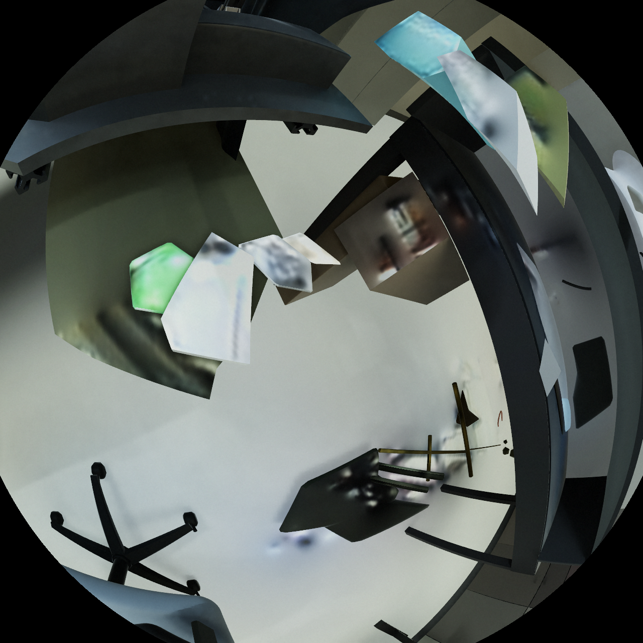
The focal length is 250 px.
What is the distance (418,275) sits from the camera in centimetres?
49.6

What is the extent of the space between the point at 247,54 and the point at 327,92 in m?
0.067

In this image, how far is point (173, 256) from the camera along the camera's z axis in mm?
231

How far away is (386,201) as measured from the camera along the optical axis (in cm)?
42.9

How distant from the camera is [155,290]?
21.6cm

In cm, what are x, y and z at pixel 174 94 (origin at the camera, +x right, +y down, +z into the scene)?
(-6.7, -10.4, 6.3)

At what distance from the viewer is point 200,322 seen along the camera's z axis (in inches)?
9.30

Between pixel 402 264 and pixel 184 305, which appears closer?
pixel 184 305

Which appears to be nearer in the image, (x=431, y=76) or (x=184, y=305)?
(x=431, y=76)

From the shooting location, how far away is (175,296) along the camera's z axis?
0.749 feet

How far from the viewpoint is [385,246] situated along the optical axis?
47.7 centimetres

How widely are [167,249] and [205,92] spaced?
19.9cm

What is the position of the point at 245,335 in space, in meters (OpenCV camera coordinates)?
(-0.082, 0.016, 0.257)

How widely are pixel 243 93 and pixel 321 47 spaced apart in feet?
0.216

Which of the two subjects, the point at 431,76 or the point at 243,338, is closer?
the point at 431,76

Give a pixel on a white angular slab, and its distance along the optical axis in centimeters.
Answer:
(218, 326), 24.5 centimeters

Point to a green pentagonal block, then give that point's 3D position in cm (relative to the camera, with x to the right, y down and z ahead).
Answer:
[172, 264], at (-16.2, -6.1, 22.8)

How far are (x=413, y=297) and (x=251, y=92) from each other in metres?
0.603

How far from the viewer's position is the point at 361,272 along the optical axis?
558 millimetres
